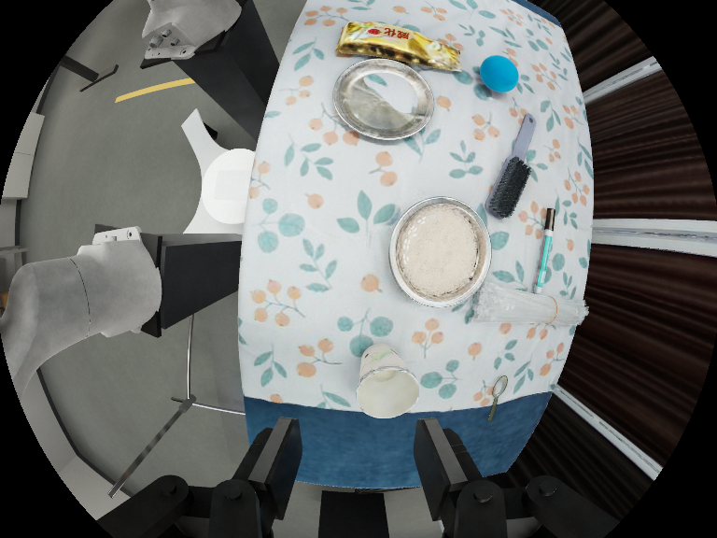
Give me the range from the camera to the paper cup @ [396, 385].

Somewhere near 12.1 inches.

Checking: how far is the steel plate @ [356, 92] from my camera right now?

Depth: 11.4 inches.

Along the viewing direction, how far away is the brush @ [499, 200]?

Roughly 11.3 inches from the viewpoint.

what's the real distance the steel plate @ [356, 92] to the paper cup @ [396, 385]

I'd say 15.8 inches.

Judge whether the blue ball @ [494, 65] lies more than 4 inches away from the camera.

Yep

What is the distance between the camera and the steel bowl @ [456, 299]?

Roughly 11.5 inches from the viewpoint.

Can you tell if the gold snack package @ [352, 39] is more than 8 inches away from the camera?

Yep

